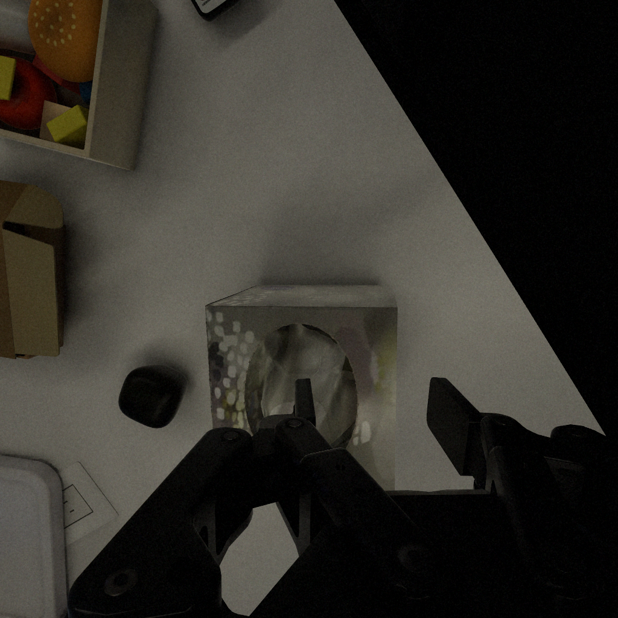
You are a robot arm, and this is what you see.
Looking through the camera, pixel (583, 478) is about 11.1 cm away.
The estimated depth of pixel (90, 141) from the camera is 28.9 cm.
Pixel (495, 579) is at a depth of 7.0 cm.
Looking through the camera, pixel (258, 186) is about 34.2 cm away.
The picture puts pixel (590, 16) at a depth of 91.4 cm.
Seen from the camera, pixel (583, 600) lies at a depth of 6.1 cm.
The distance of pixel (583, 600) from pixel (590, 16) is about 127.8 cm.
